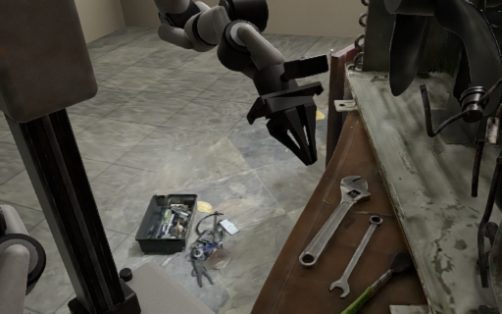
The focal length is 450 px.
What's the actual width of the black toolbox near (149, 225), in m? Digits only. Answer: 0.22
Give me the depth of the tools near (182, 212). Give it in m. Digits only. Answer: 1.98
